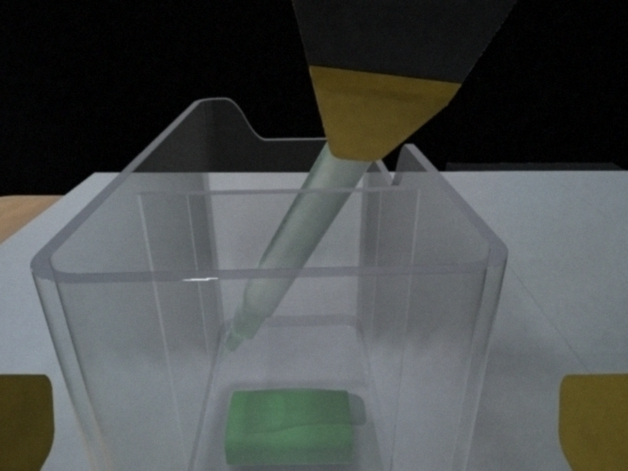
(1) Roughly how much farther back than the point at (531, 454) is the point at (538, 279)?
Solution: 3.9 inches
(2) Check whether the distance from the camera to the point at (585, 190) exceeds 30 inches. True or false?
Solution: false
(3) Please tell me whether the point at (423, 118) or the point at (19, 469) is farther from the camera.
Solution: the point at (423, 118)
